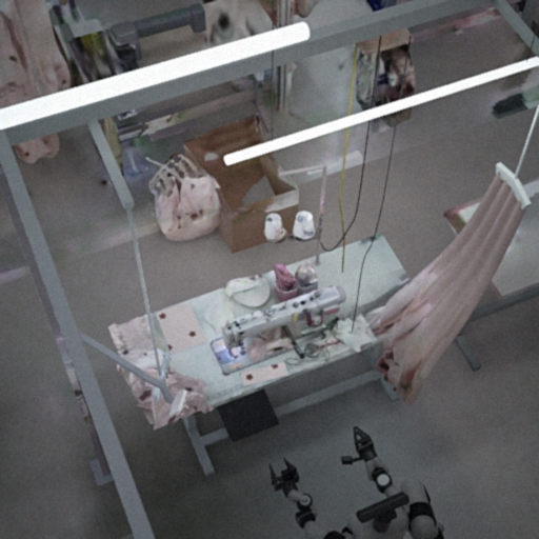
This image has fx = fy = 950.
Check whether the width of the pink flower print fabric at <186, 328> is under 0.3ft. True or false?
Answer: False.
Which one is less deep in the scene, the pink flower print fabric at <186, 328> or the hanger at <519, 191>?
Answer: The hanger.
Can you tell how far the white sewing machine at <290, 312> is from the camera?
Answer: 13.2ft.
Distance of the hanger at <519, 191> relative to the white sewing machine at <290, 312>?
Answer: 3.6ft.
